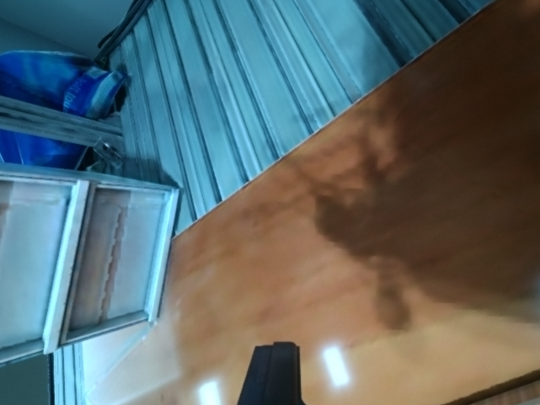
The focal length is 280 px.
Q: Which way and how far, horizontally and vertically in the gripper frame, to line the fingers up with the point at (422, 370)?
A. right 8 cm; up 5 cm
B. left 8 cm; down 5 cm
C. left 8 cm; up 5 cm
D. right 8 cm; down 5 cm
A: D
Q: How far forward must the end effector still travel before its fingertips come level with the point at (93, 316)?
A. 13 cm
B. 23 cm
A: B
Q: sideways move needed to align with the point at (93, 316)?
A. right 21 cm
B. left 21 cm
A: B
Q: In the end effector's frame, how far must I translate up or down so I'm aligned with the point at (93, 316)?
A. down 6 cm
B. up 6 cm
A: A
